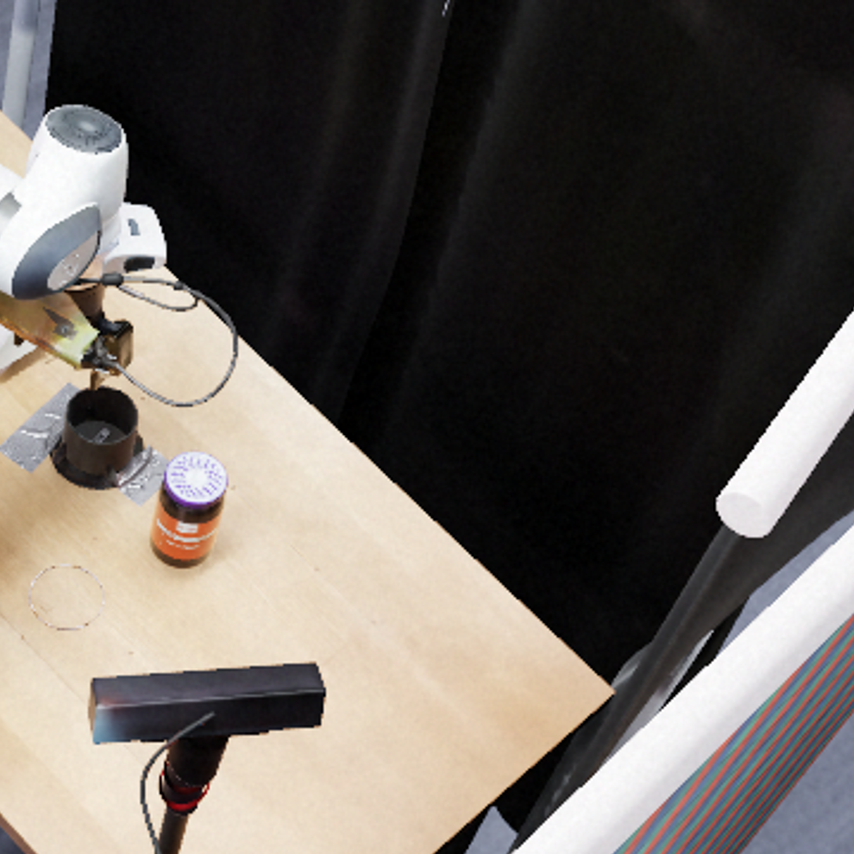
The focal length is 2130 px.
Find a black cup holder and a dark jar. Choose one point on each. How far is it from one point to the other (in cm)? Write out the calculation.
Black cup holder: pixel (67, 415), depth ~ 230.5 cm
Dark jar: pixel (191, 531), depth ~ 223.3 cm
Difference across the image ~ 18.7 cm
Depth difference = 230.5 - 223.3 = 7.2 cm
Distance = sqrt(difference across the image**2 + depth difference**2) = sqrt(18.7**2 + 7.2**2) = 20.0 cm
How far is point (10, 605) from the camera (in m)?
2.236
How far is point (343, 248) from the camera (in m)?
2.668
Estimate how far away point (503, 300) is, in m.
2.558
